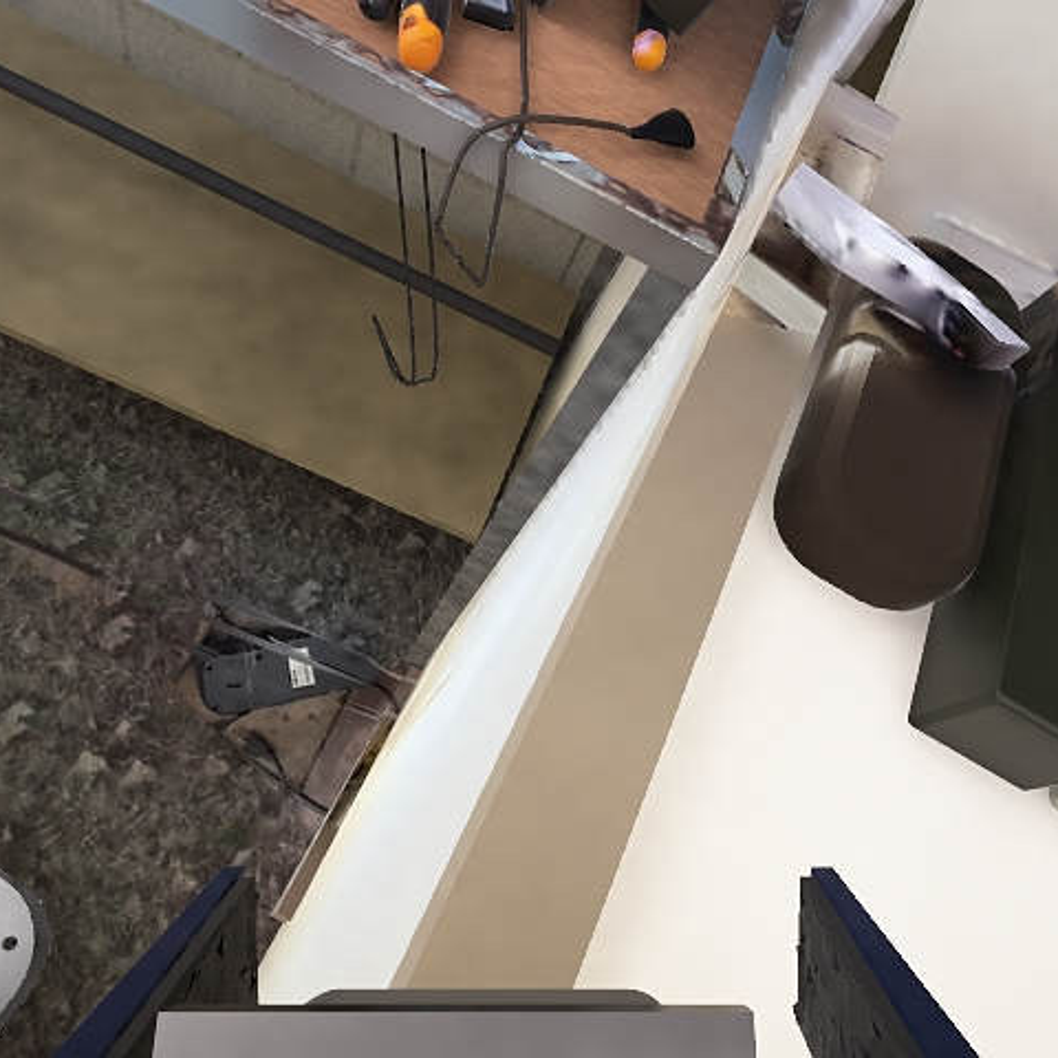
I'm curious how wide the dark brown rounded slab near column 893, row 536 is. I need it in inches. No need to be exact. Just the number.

4

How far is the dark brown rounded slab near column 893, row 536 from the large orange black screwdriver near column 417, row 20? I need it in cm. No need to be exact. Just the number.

39

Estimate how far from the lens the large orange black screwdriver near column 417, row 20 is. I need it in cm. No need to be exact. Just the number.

51

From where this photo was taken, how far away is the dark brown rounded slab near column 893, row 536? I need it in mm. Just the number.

376

